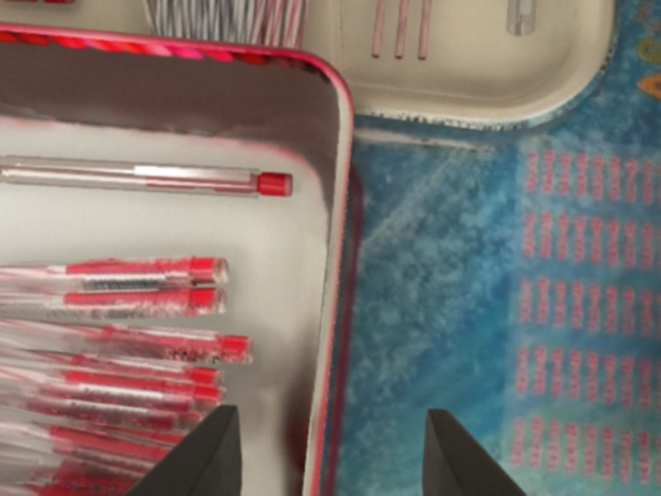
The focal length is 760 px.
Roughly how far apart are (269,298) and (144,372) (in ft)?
0.148

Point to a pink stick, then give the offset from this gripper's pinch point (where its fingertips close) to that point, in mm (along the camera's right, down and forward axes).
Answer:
[398,56], offset (23, -95, 148)

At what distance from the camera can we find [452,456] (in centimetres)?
9.1

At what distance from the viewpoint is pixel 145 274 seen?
0.778ft

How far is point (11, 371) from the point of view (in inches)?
8.75

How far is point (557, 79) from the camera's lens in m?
0.251

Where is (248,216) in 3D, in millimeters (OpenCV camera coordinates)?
(-27, -10, 251)

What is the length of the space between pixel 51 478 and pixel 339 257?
113 mm

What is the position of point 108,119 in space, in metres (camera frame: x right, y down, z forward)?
(-0.075, -0.044, 0.257)

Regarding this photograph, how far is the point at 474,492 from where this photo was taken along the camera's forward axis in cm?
8.1

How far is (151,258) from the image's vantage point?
0.240 metres

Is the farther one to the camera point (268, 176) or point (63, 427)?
point (268, 176)

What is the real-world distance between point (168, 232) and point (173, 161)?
0.025 m

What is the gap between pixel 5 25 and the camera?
0.672 feet

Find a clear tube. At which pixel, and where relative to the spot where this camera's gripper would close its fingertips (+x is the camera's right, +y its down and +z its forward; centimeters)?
[526, 11], offset (6.6, -10.8, 14.1)

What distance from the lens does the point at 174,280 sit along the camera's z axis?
0.781 ft

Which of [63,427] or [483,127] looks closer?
[63,427]

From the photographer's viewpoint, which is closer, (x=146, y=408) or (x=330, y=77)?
(x=330, y=77)

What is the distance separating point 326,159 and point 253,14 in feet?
0.195

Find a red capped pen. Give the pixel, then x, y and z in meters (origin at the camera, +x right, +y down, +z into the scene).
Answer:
(125,179), at (-0.067, -0.022, 0.246)
